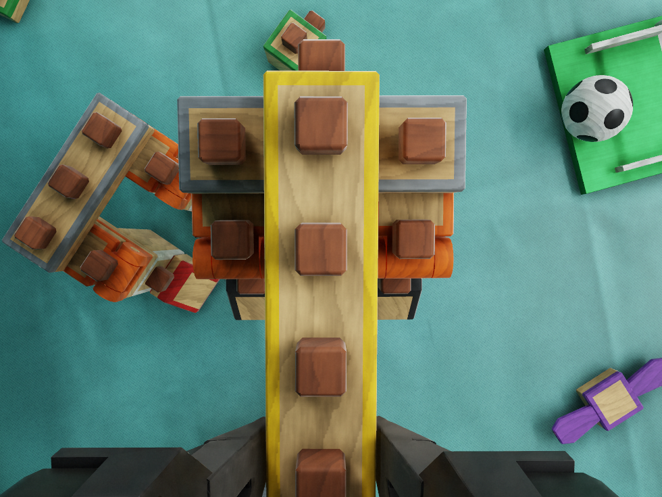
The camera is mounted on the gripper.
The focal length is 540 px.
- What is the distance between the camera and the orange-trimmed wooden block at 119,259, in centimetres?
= 30.4
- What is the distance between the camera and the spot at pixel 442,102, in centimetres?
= 17.8
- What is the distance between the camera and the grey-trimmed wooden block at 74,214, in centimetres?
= 28.8
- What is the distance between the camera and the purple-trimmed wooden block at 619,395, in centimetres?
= 38.9
